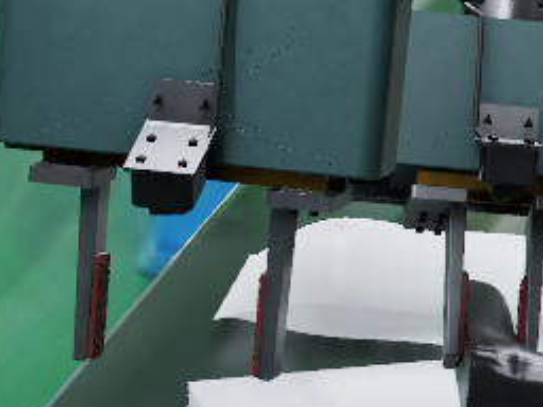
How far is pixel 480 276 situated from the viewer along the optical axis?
2830mm

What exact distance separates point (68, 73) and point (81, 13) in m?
0.023

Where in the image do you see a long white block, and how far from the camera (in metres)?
(431, 391), 2.729 metres

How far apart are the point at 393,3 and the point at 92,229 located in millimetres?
149

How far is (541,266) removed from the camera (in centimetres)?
248.0

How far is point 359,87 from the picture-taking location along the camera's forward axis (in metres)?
2.127

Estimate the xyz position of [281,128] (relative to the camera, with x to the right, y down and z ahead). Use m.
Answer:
(0.004, -0.028, 2.136)

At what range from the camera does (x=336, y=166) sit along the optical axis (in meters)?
2.133

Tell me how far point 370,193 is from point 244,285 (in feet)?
1.213

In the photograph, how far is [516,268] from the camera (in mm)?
2830

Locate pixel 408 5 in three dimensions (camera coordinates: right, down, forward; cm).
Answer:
(5.2, -7.5, 214.9)

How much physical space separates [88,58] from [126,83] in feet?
0.057

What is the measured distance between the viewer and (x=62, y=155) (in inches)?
85.55

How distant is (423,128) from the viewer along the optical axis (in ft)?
8.155

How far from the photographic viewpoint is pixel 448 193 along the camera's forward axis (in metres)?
2.478
